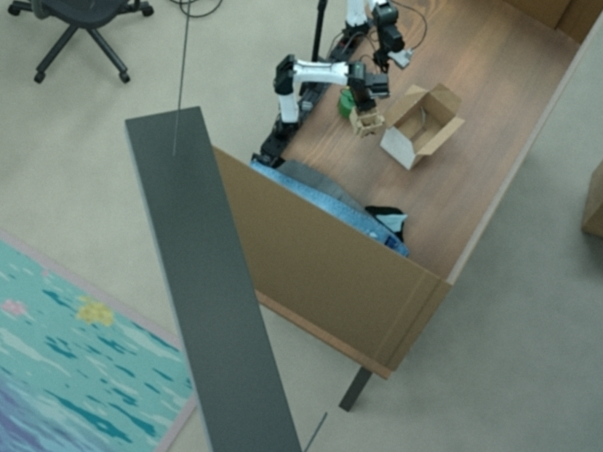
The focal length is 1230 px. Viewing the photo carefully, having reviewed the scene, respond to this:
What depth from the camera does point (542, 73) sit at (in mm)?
4828

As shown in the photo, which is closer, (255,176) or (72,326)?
(255,176)

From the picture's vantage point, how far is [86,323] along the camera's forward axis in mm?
4903

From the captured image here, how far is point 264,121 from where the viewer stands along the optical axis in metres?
5.412

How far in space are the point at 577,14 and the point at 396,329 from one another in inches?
64.35

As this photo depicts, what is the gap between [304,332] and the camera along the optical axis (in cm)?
502.4

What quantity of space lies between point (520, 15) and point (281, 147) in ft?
3.876

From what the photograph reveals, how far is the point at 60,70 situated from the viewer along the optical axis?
211.70 inches

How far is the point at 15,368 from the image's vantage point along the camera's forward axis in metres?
4.785

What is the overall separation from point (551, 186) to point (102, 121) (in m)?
1.993

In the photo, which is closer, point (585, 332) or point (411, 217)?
point (411, 217)

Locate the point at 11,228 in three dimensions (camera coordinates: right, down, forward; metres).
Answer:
(-1.191, 0.010, 5.035)

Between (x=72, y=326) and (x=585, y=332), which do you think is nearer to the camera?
(x=72, y=326)

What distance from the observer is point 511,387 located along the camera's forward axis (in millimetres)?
5050

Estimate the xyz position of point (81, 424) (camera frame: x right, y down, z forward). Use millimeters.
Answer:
(-849, 764, 4730)

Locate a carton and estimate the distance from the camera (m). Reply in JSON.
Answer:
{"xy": [444, 113], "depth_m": 4.595}

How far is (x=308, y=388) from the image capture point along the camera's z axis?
4.927 metres

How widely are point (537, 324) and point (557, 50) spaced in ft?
3.766

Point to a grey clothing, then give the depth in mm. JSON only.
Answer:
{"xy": [299, 168], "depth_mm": 4477}
